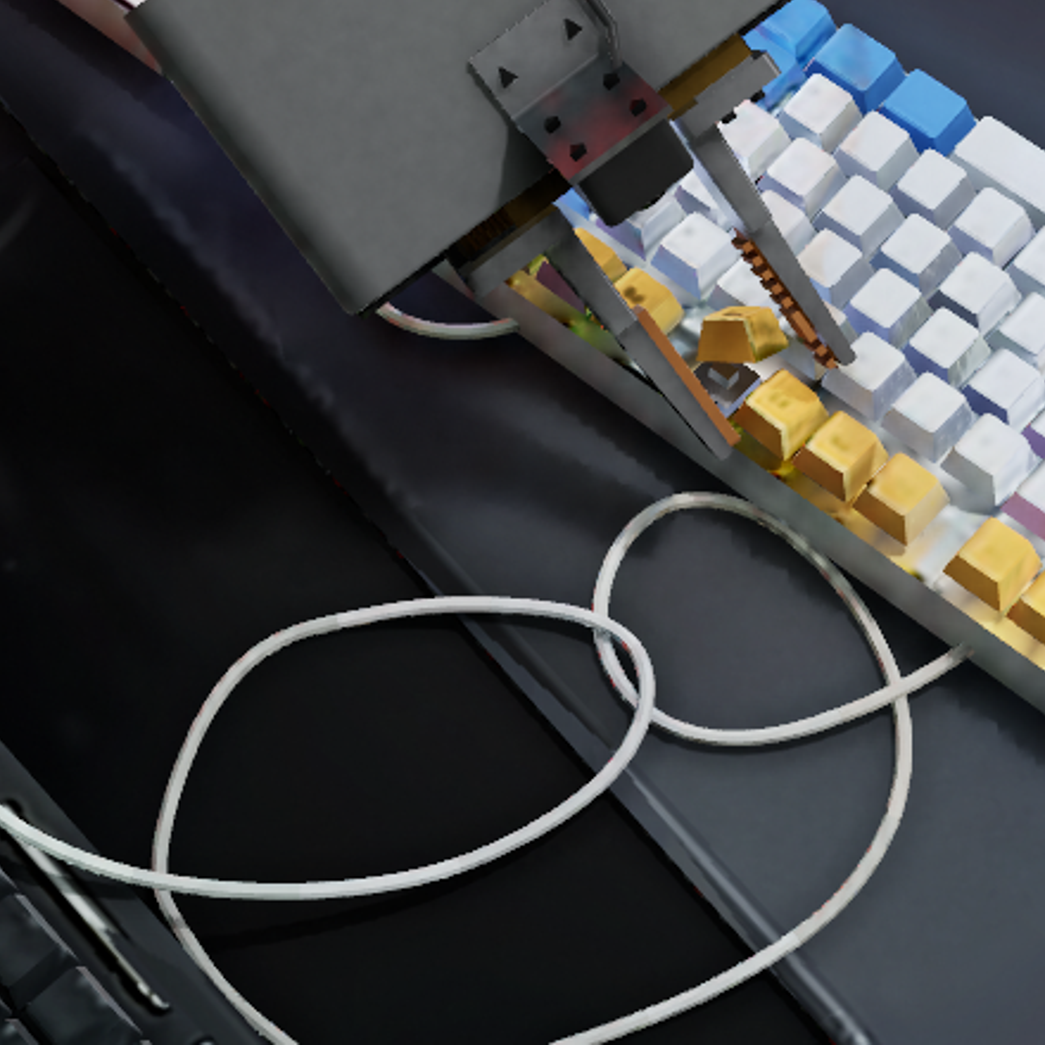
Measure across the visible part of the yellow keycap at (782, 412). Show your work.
True span ≈ 1.7 cm
Edge pixels: (756, 439), (808, 387)
Span in the image = sqrt((808 - 756)^2 + (439 - 387)^2) = 74 px
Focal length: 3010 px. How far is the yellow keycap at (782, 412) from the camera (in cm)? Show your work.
Distance from the camera = focal length * true span / span in the image = 3010 * 1.7 / 74 = 69.1 cm
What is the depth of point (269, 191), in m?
0.667
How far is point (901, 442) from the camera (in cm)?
72.8
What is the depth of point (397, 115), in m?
0.665
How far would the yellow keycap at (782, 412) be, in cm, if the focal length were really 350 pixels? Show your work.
Distance from the camera = focal length * true span / span in the image = 350 * 1.7 / 74 = 8.0 cm
